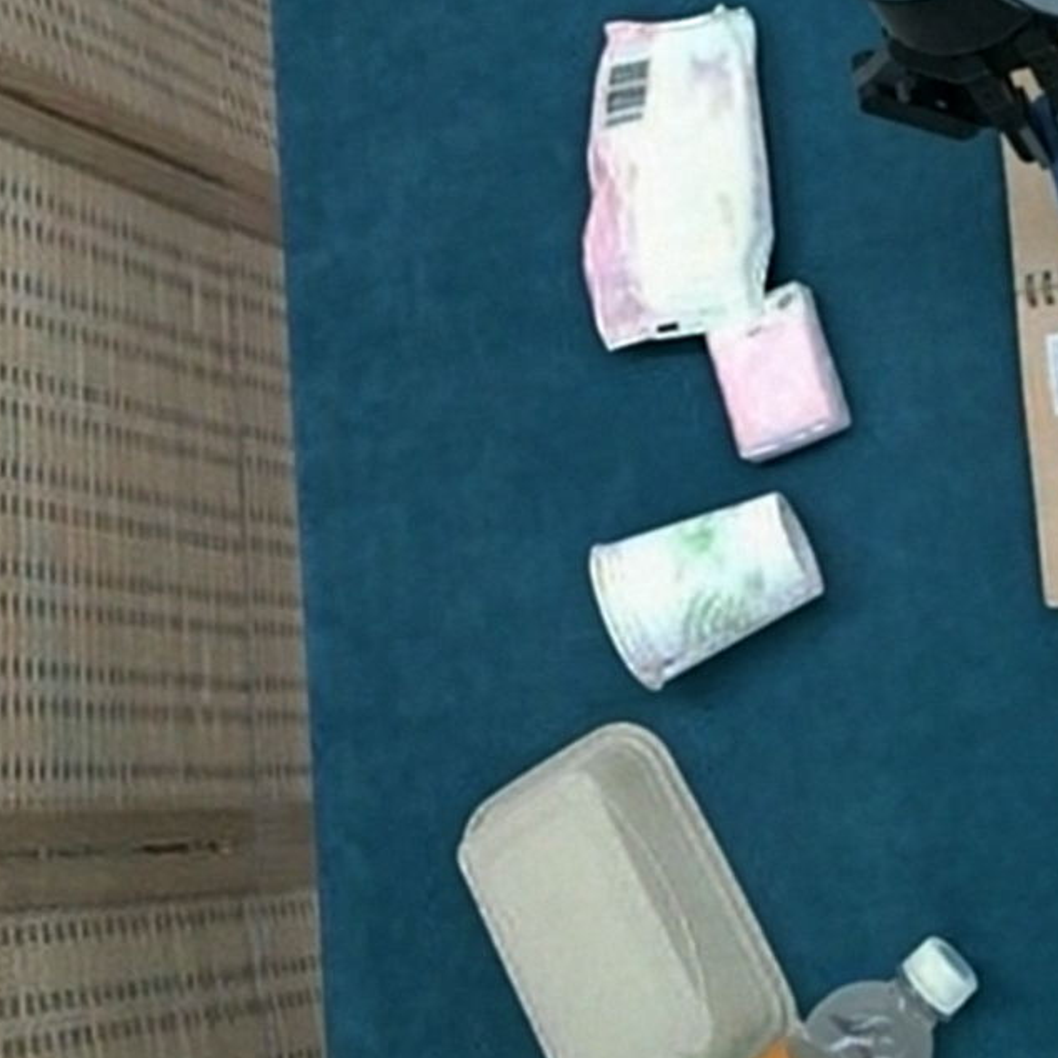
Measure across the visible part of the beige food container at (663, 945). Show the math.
Real span: about 11.4 cm
Endpoints: (516, 990), (736, 881)
Span in the image = sqrt((736 - 516)^2 + (990 - 881)^2) = 246 px
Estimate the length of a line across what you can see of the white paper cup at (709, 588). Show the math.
Real span: about 6.2 cm
Endpoints: (677, 523), (735, 641)
Span in the image = sqrt((735 - 677)^2 + (641 - 523)^2) = 131 px
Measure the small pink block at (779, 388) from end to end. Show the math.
Real span: about 6.6 cm
Endpoints: (757, 318), (798, 446)
Span in the image = sqrt((798 - 757)^2 + (446 - 318)^2) = 134 px
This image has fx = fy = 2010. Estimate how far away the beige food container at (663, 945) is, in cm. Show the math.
Depth = focal length * real span / span in the image = 2010 * 11.4 / 246 = 93.1 cm
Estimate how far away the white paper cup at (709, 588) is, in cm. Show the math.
Depth = focal length * real span / span in the image = 2010 * 6.2 / 131 = 95.1 cm
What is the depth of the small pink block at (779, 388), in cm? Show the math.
Depth = focal length * real span / span in the image = 2010 * 6.6 / 134 = 99.0 cm
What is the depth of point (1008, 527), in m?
0.948
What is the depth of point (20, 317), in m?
1.320
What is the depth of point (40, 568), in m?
1.293
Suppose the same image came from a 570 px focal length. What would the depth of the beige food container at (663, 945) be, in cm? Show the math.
Depth = focal length * real span / span in the image = 570 * 11.4 / 246 = 26.4 cm
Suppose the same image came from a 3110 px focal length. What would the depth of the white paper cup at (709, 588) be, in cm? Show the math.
Depth = focal length * real span / span in the image = 3110 * 6.2 / 131 = 147.2 cm
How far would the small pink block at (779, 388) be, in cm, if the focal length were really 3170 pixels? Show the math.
Depth = focal length * real span / span in the image = 3170 * 6.6 / 134 = 156.1 cm
